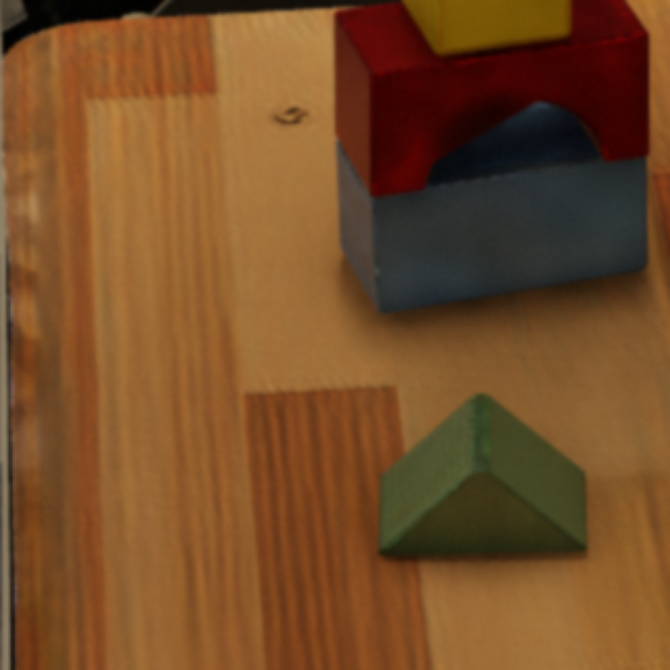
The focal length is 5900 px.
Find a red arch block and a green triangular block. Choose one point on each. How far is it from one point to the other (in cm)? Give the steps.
Red arch block: pixel (398, 126), depth ≈ 120.0 cm
Green triangular block: pixel (444, 503), depth ≈ 113.1 cm
Difference in the image plane ≈ 7.0 cm
Depth difference = 120.0 − 113.1 = 6.9 cm
Straight-line distance = √(difference in the image plane² + depth difference²) = √(7.0² + 6.9²) = 9.8 cm
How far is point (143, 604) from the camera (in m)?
1.123
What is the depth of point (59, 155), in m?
1.285
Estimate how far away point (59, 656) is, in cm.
110.7
